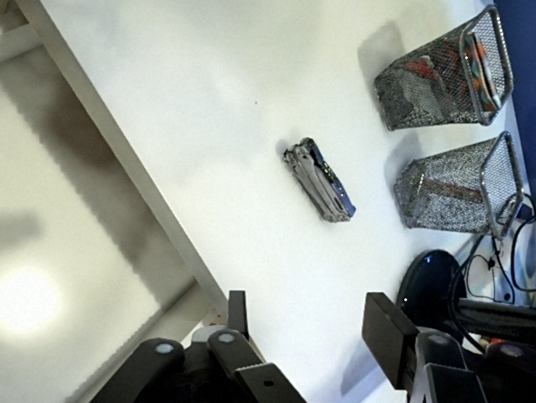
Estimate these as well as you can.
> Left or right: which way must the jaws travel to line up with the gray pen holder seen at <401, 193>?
Right.
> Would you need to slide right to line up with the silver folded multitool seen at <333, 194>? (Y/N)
Y.
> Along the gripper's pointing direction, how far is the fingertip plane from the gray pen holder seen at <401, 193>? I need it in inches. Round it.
14in.
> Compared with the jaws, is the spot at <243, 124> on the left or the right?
Left.
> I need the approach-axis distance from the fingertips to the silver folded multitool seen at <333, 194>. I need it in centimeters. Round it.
22cm.
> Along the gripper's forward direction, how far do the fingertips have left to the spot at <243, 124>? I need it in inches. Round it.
8in.
